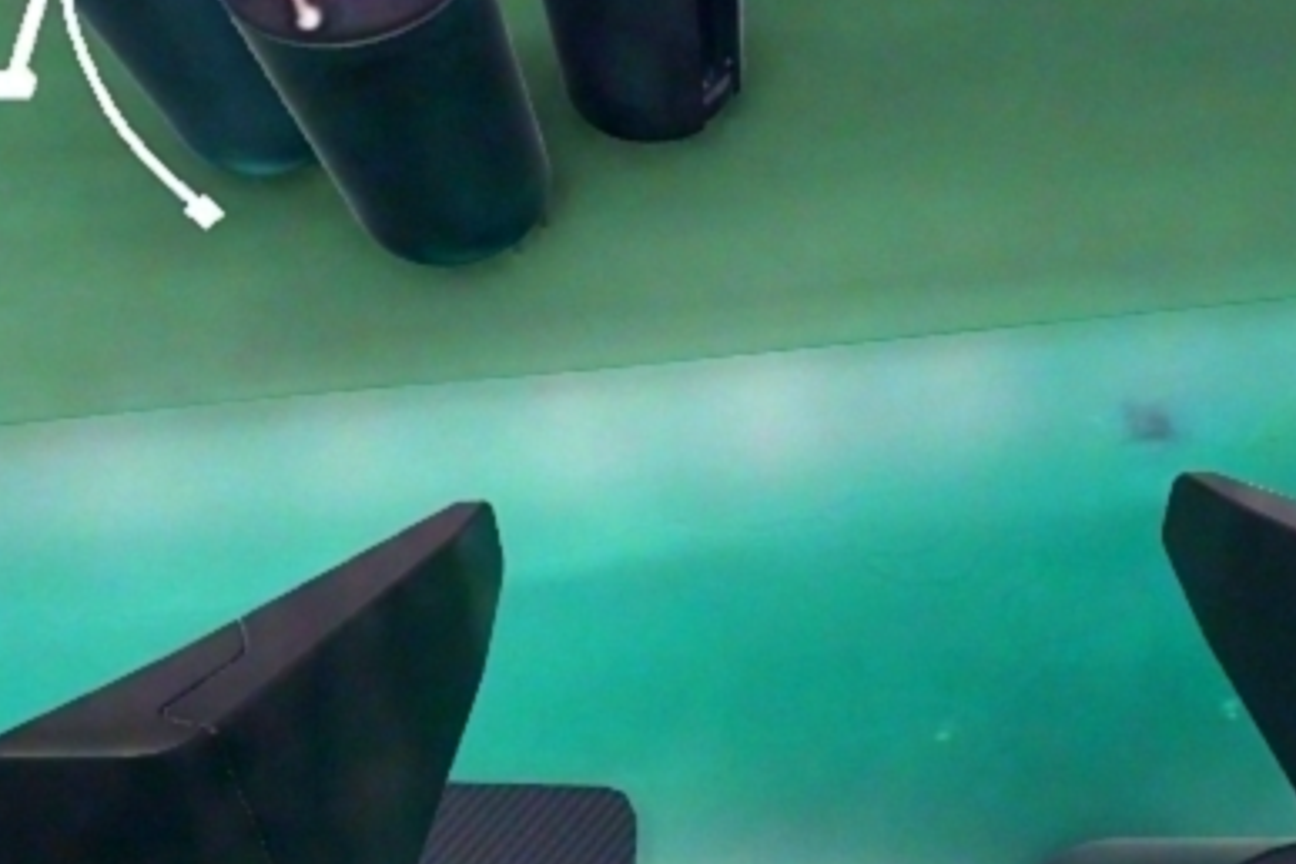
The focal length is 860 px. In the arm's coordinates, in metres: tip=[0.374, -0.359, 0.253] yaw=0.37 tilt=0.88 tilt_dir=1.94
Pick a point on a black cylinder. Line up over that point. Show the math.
Black cylinder: at (390, 41)
Spot straight below the gripper: (790, 705)
Offset right in the picture ≈ -0.105 m
Offset up in the picture ≈ 0.176 m
Picture right, in the arm's axes = (cos(yaw), sin(yaw)) = (cos(0.37), sin(0.37)) = (0.932, 0.362)
Picture up, in the arm's axes = (-sin(yaw), cos(yaw)) = (-0.362, 0.932)
Move = offset right × picture right + offset up × picture up = -0.105 × (0.932, 0.362) + 0.176 × (-0.362, 0.932) = (-0.162, 0.126) m
New position = tip + move = (0.374, -0.359) + (-0.162, 0.126) = (0.212, -0.233) m
Length of the move = √((-0.162)² + 0.126²) = 0.205 m
Lined up already (within 0.02 m)? 0.205 ≥ 0.02, so no
